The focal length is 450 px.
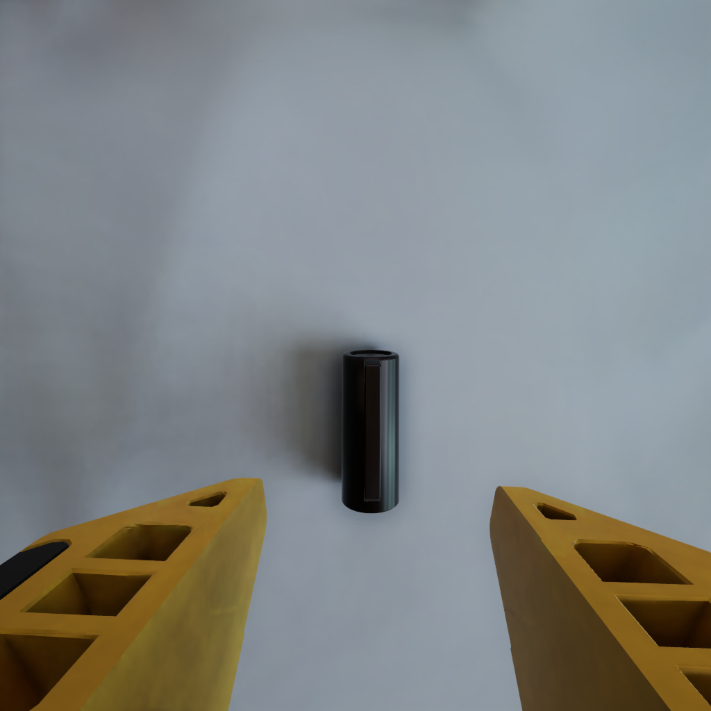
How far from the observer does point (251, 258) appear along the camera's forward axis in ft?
0.43

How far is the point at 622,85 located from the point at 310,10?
86mm

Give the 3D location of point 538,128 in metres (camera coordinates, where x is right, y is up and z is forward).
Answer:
(0.050, 0.062, 0.122)

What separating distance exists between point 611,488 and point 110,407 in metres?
0.16

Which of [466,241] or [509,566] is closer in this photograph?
[509,566]

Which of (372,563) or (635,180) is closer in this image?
(635,180)

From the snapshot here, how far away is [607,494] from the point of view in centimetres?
13.8

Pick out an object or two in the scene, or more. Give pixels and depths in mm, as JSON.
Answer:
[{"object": "black marker cap", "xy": [380, 450], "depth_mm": 119}]

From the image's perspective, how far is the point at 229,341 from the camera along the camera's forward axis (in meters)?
0.14

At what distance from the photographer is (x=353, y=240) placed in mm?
130

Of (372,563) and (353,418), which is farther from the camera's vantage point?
(372,563)

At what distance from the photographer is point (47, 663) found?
5.1 cm

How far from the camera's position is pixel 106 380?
0.456ft

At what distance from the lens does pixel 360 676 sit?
0.15 meters

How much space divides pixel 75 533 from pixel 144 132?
4.34 inches

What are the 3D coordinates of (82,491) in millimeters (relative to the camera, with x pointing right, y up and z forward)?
(-88, -44, 144)

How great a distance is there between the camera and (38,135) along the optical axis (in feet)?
0.43

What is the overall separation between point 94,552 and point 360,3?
0.458 feet
